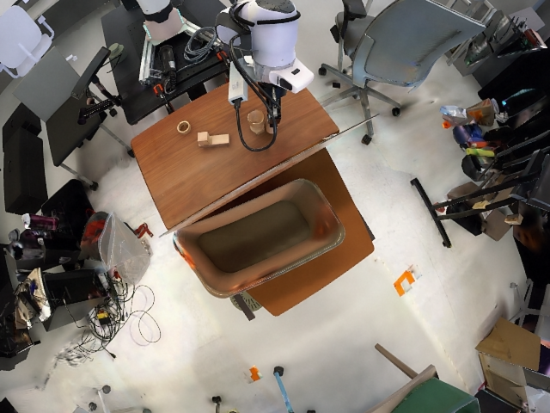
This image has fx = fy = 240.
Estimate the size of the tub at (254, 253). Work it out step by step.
Real size ~ 40.9 cm
Edges: (191, 268), (332, 208)
Size in the image = sqrt((332 - 191)**2 + (268 - 208)**2) = 153 px
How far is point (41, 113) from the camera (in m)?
0.935
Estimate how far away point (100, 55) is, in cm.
45.3
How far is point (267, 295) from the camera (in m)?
0.740
